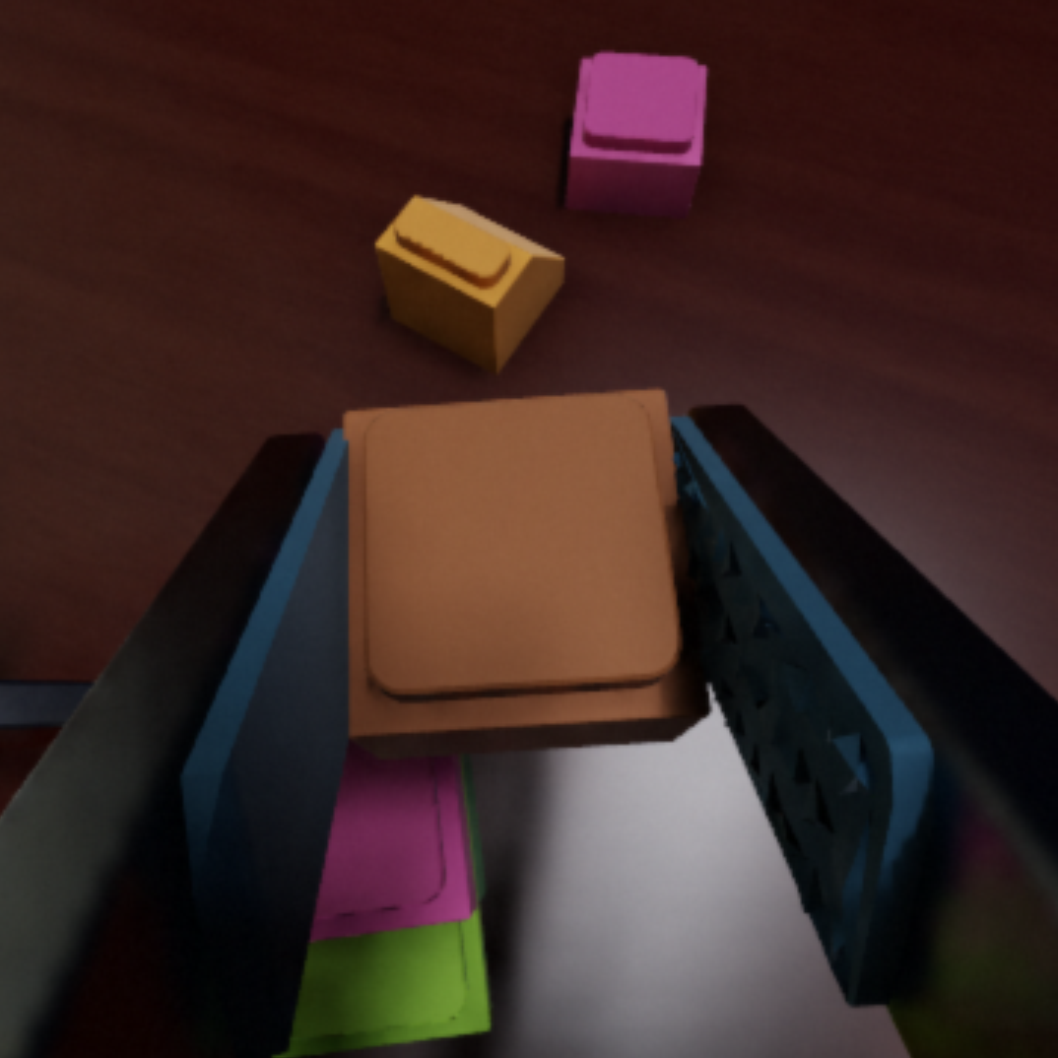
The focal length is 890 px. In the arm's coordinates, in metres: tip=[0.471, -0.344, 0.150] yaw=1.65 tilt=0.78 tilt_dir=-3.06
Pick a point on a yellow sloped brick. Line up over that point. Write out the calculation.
Yellow sloped brick: pixel (435, 261)
Spot straight below the gripper: (513, 683)
Gap right in the picture: about -0.011 m
Gap up in the picture: about 0.087 m
Picture right, in the arm's axes = (cos(yaw), sin(yaw)) = (cos(1.65), sin(1.65)) = (-0.079, 0.997)
Picture up, in the arm's axes = (-sin(yaw), cos(yaw)) = (-0.997, -0.079)
Move = gap right * picture right + gap up * picture up = -0.011 * (-0.079, 0.997) + 0.087 * (-0.997, -0.079) = (-0.086, -0.018) m
Goal = tip + move = (0.471, -0.344) + (-0.086, -0.018) = (0.385, -0.362) m
Length of the move = sqrt((-0.086)^2 + (-0.018)^2) = 0.088 m
Already lined up (within 0.02 m)? 0.088 >= 0.02, so no
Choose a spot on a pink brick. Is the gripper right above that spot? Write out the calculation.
Pink brick: pixel (648, 172)
Spot straight below the gripper: (513, 683)
Gap right in the picture: about 0.041 m
Gap up in the picture: about 0.120 m
Picture right, in the arm's axes = (cos(yaw), sin(yaw)) = (cos(1.65), sin(1.65)) = (-0.079, 0.997)
Picture up, in the arm's axes = (-sin(yaw), cos(yaw)) = (-0.997, -0.079)
Move = gap right * picture right + gap up * picture up = 0.041 * (-0.079, 0.997) + 0.120 * (-0.997, -0.079) = (-0.123, 0.031) m
Goal = tip + move = (0.471, -0.344) + (-0.123, 0.031) = (0.348, -0.313) m
Length of the move = sqrt((-0.123)^2 + 0.031^2) = 0.127 m
Lined up (within 0.02 m)? 0.127 >= 0.02, so no
